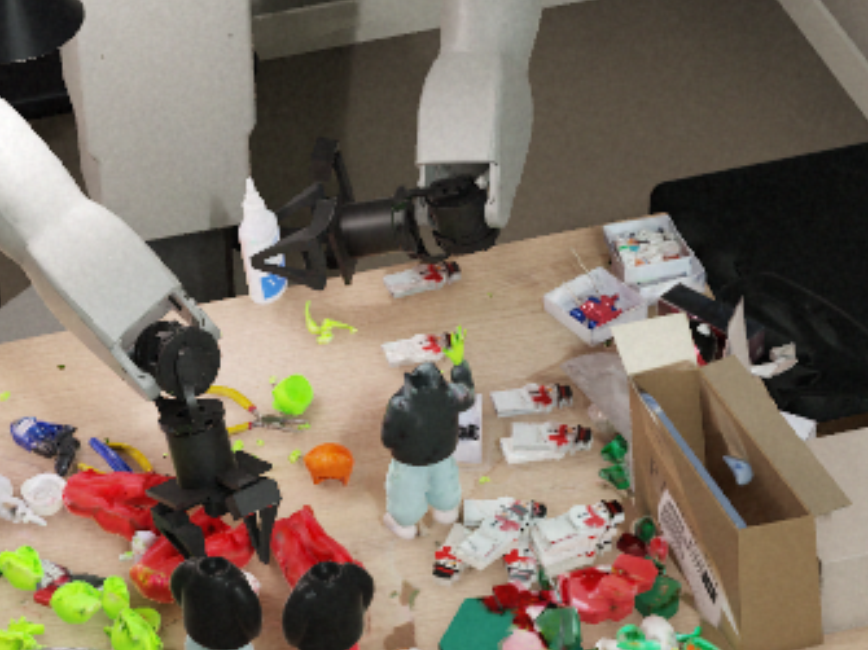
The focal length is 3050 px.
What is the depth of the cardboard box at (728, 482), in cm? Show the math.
Physical span ≈ 33.9 cm
Edge pixels: (624, 323), (821, 623)
Span in pixels = √((821 − 624)² + (623 − 323)²) = 359 px
Depth = focal length × physical span ÷ span in pixels = 3050 × 33.9 ÷ 359 = 288.0 cm
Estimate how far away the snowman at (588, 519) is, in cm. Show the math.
Physical span ≈ 8.2 cm
Edge pixels: (541, 534), (624, 509)
Span in pixels = √((624 − 541)² + (534 − 509)²) = 87 px
Depth = focal length × physical span ÷ span in pixels = 3050 × 8.2 ÷ 87 = 287.5 cm
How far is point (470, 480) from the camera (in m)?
2.99
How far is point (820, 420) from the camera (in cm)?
304.6
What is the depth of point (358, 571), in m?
2.65
